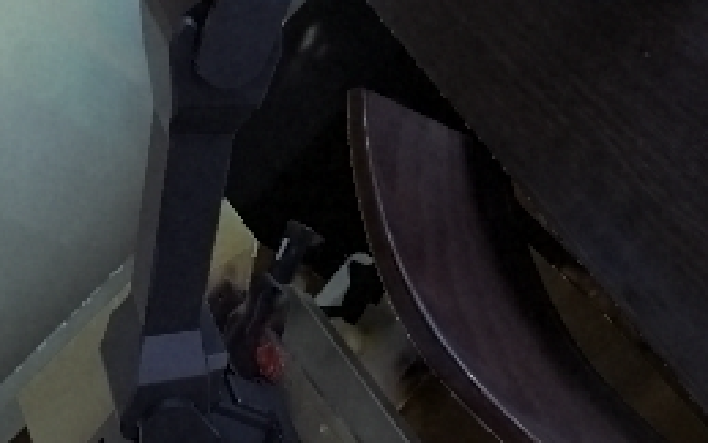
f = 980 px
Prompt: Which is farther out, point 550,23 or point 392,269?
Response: Point 550,23

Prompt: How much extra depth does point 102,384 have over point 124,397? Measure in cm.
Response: 29.7 cm

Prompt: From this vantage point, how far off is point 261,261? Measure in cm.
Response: 212.5 cm

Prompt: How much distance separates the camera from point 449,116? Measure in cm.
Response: 180.9 cm

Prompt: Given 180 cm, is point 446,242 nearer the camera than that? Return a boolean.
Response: True

